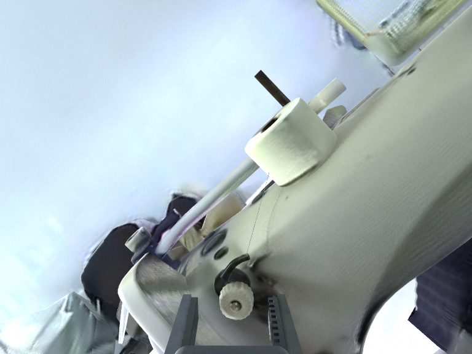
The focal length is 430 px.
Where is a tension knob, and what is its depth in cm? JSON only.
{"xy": [238, 296], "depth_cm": 18.9}
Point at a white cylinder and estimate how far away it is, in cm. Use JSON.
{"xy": [299, 129], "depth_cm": 21.4}
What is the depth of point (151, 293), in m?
0.202
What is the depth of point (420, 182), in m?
0.199
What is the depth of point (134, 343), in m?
0.875
